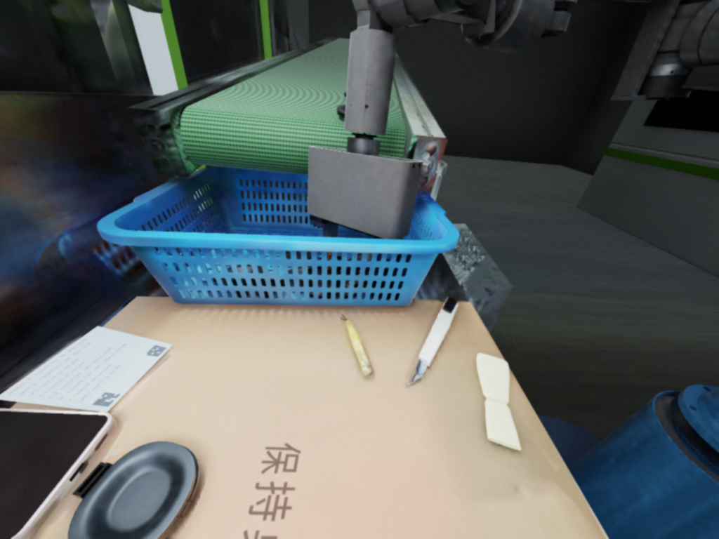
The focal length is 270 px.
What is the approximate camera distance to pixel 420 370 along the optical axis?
28.1 centimetres

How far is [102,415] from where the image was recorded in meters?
0.215

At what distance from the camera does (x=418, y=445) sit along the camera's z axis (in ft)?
0.738

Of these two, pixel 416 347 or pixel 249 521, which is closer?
pixel 249 521

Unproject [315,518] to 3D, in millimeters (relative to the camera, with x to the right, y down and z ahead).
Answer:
(-30, 169, 181)

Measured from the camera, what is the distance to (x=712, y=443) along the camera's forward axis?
308 millimetres

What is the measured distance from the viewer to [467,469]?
21.3cm

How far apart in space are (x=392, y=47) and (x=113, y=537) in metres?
0.419

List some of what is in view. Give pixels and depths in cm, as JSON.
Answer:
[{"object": "blue plastic basket", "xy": [231, 209], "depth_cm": 53.6}, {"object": "dark grey lid", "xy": [107, 511], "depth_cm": 16.8}, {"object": "white paper label", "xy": [111, 375], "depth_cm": 25.4}, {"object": "white utility knife", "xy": [437, 328], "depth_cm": 33.2}, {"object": "cream scraper", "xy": [496, 377], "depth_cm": 28.2}]

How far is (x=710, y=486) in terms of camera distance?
304 millimetres

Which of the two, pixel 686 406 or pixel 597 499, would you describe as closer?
pixel 686 406

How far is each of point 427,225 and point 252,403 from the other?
301mm

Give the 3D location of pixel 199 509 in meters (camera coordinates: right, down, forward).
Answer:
(-0.109, 0.162, 0.180)

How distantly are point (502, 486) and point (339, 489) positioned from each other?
125mm

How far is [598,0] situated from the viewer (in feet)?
1.307

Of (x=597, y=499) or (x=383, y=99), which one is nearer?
(x=383, y=99)

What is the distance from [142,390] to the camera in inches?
9.68

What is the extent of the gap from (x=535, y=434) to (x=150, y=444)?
12.42 inches
